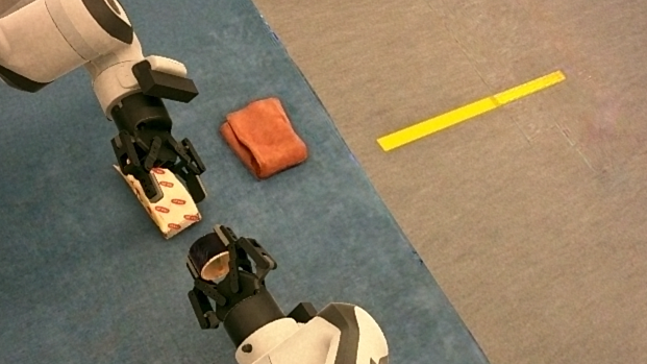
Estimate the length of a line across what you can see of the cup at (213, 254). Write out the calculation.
Actual size ~ 5.0 cm
Edge pixels: (194, 264), (227, 248)
Apparent size = sqrt((227 - 194)**2 + (264 - 248)**2) = 37 px
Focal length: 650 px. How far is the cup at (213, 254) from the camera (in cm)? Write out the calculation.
Depth = focal length * actual size / apparent size = 650 * 5.0 / 37 = 87.8 cm
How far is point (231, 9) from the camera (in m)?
1.37
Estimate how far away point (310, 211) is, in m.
1.19
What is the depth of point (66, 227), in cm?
107.4
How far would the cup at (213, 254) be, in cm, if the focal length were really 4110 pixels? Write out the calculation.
Depth = focal length * actual size / apparent size = 4110 * 5.0 / 37 = 555.4 cm
